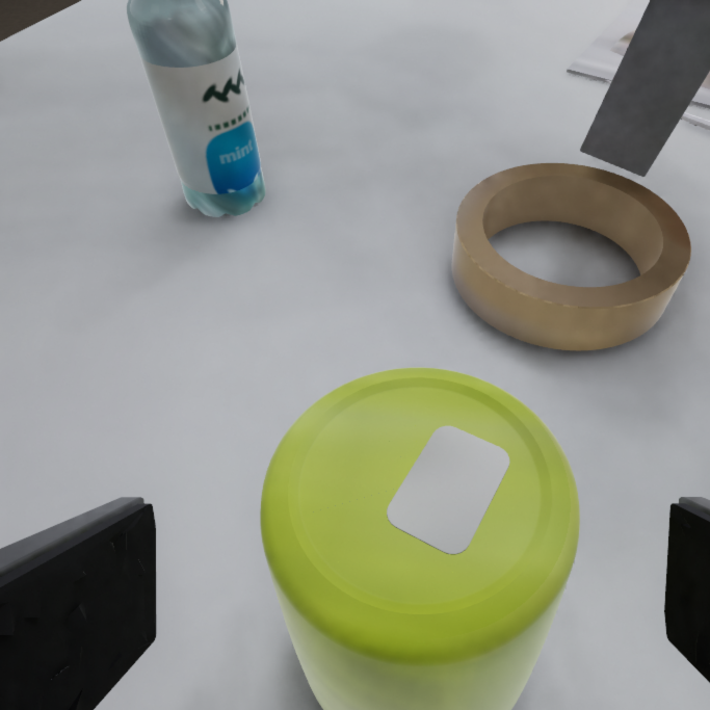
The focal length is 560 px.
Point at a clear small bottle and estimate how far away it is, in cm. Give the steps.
Position in the image: (199, 94)
Edge pixels: (158, 113), (247, 94)
Size in the image = √((247 − 158)² + (113 − 94)²) = 91 px
Real size ≈ 3.9 cm
Distance from the camera = focal length × real size ÷ size in the image = 560 × 3.9 ÷ 91 = 24.0 cm
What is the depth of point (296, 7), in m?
0.441
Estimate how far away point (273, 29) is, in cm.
41.6
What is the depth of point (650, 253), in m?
0.246
